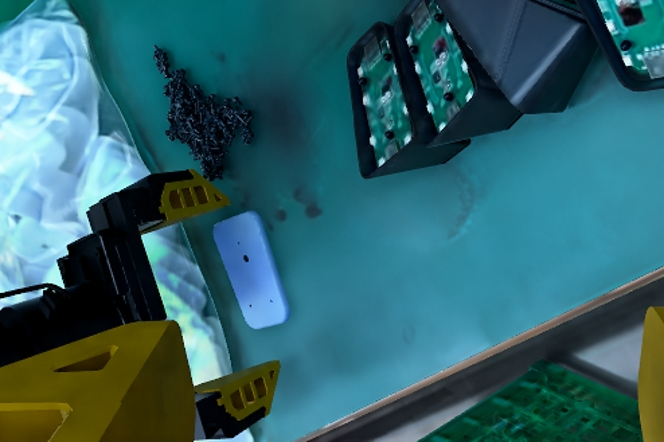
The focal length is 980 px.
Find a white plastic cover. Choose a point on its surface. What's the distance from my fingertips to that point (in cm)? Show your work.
Where the fingertips would meet: at (410, 342), depth ≈ 10.4 cm
White plastic cover: at (245, 245), depth ≈ 59.4 cm
Ahead = object depth - fingertip depth = 59.4 - 10.4 = 49.0 cm
Right of the fingertips ≈ -6.5 cm
Down from the fingertips ≈ 2.6 cm
Straight-line distance = √(ahead² + right² + down²) = √(49.0² + (-6.5)² + 2.6²) = 49.5 cm
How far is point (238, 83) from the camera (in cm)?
56.9
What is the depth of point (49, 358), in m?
0.092
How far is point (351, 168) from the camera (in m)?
0.517
